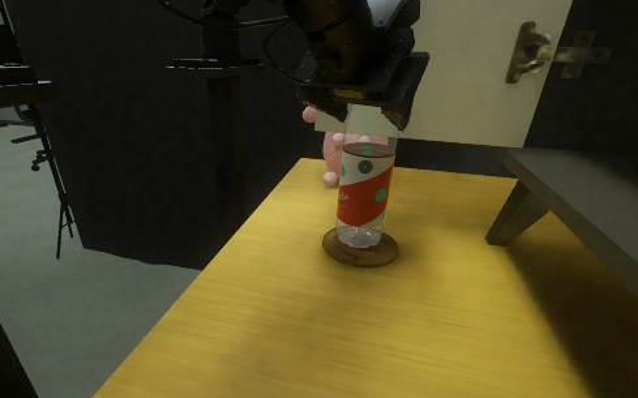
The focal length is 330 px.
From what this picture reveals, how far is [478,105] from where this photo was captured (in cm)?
41.3

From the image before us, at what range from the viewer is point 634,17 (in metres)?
0.380

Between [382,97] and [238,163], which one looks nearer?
[382,97]

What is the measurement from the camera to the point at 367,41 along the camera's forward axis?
0.924ft

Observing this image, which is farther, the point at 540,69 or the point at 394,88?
the point at 540,69

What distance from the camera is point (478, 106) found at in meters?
0.413

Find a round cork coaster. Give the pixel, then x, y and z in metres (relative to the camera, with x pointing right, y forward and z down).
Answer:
(373, 256), at (0.067, 0.419, 0.074)

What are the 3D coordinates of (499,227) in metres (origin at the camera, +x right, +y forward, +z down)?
(0.239, 0.459, 0.040)

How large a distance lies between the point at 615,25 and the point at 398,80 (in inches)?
10.52

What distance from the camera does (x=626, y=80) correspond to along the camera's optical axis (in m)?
0.401

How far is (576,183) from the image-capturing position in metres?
0.322

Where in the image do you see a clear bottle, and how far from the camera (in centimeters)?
(363, 141), 37.4 centimeters

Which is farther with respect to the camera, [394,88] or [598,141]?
[598,141]

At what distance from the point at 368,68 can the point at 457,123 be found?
0.180 metres

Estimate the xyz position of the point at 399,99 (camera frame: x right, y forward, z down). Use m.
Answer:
(0.068, 0.294, -0.085)

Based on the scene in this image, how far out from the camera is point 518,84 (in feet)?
1.302

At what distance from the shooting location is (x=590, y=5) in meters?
0.382

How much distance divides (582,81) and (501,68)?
9.8 centimetres

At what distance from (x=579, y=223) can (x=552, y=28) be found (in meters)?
0.233
